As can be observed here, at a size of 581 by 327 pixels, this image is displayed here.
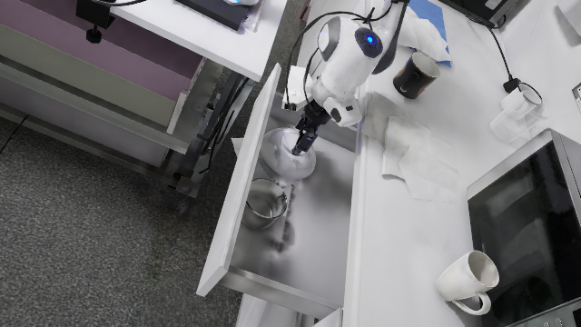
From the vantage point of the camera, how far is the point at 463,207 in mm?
1047

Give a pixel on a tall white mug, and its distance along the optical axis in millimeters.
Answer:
(472, 267), 853 millimeters

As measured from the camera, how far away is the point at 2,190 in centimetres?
150.9

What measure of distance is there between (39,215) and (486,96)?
1512mm

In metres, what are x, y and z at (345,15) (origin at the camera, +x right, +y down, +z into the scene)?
(0.215, -0.577, 1.762)

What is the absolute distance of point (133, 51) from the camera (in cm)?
134.3

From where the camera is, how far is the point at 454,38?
156.7 cm

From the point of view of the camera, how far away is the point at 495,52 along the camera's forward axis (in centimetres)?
165.2

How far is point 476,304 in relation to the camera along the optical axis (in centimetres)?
88.8

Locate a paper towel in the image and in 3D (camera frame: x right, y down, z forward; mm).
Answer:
[435,150], at (363, -33, 1129)

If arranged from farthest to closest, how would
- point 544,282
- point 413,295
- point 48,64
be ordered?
point 48,64 > point 413,295 > point 544,282

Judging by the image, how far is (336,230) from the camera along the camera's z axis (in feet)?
3.630

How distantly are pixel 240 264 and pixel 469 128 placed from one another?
755 millimetres

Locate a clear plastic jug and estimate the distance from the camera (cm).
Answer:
[510, 122], 125.2 cm

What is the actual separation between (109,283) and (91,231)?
0.201 meters

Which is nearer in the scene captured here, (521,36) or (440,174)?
(440,174)

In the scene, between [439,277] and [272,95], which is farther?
[272,95]

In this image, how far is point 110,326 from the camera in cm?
141.3

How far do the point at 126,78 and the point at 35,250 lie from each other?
24.60 inches

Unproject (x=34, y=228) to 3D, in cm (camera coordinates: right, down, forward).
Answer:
(-84.5, 21.4, 148.3)
